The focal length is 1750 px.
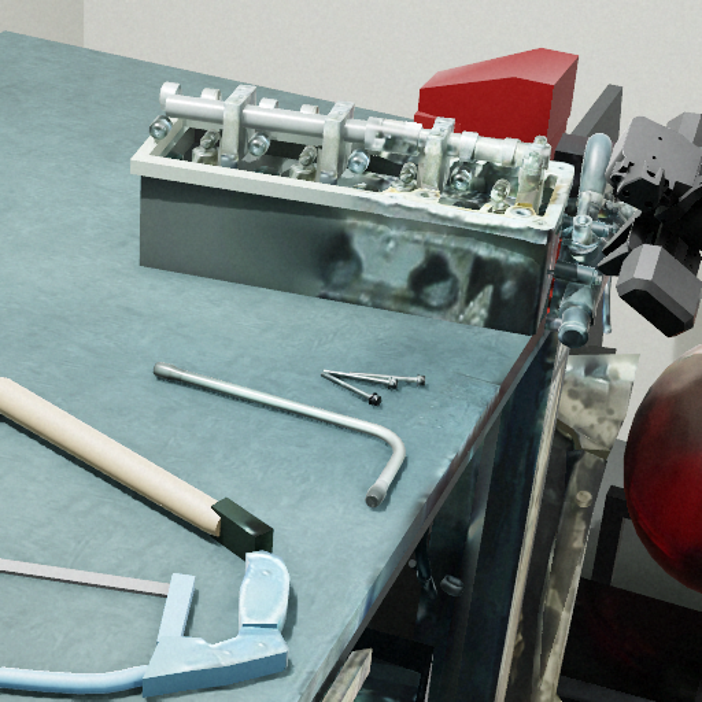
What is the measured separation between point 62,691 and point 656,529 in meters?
1.240

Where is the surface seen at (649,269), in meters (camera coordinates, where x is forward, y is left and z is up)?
(1.237, -0.211, 0.058)

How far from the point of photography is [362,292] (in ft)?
4.881

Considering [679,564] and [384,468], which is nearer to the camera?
[384,468]

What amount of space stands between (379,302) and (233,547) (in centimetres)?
37.3

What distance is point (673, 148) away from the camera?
125.8cm

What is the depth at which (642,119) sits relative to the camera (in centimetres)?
126.4

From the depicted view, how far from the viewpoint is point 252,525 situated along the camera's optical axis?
1.163 meters

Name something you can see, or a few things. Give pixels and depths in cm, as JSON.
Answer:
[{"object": "blue hacksaw", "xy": [269, 588], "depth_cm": 111.9}]

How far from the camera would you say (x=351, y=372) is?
138.8 centimetres

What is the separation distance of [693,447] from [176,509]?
1043mm

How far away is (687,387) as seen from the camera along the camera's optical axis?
2.137 meters

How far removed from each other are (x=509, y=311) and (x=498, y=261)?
0.155 ft

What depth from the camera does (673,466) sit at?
2.109 meters

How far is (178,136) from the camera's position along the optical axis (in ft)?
5.094

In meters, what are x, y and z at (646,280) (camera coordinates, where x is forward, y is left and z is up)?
(1.231, -0.208, 0.050)

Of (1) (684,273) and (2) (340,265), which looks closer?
(1) (684,273)

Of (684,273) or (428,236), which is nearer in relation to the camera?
(684,273)
